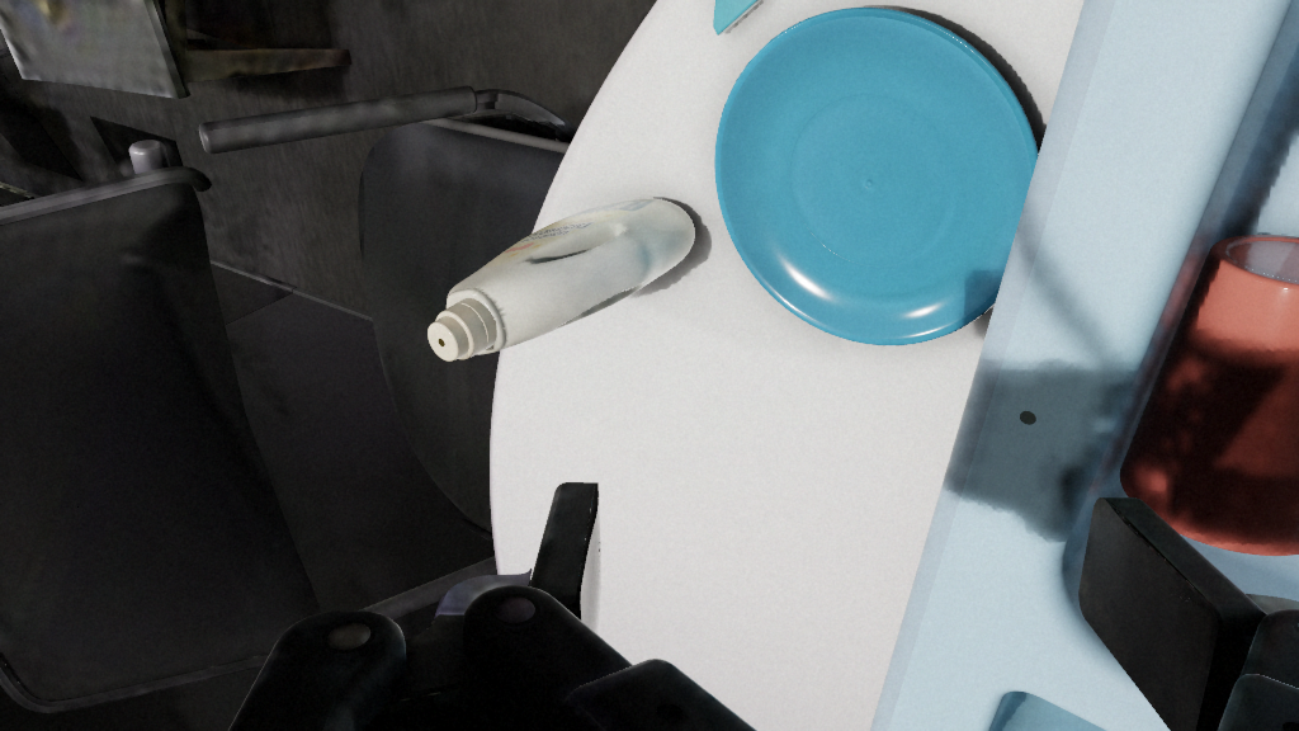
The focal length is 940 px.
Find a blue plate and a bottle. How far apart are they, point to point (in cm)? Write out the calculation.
Blue plate: at (812, 151), depth ≈ 28.3 cm
Bottle: at (642, 250), depth ≈ 29.5 cm
Offset in the image plane ≈ 5.8 cm
Depth offset = 29.5 - 28.3 = 1.2 cm
Distance = √(offset in the image plane² + depth offset²) = √(5.8² + 1.2²) = 5.9 cm
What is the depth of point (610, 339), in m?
0.374
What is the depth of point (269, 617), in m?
0.907
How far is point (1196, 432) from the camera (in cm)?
18.3
